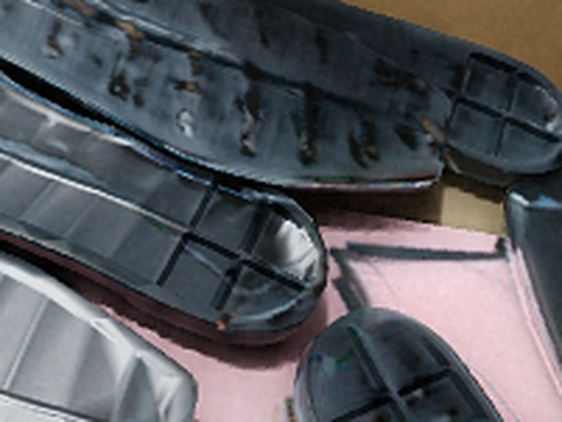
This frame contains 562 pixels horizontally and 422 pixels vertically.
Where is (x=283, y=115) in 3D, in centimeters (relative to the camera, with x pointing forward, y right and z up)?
(27.8, 0.0, 3.0)

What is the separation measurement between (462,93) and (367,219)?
0.202 ft

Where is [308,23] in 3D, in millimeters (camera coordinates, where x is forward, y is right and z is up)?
(302, 9, 64)

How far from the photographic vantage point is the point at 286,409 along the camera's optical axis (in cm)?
24.2

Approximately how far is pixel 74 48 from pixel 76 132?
0.090 ft

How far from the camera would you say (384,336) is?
252mm

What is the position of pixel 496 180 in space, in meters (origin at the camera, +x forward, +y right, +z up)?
(0.302, 0.071, 0.010)

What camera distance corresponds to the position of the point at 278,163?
266 millimetres

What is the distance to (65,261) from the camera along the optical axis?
0.234 m

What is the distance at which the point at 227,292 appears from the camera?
0.795 ft

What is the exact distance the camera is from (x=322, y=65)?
0.965 ft

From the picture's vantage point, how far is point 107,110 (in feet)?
0.841

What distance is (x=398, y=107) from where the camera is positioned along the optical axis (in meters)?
0.291

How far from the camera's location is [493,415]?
0.249m
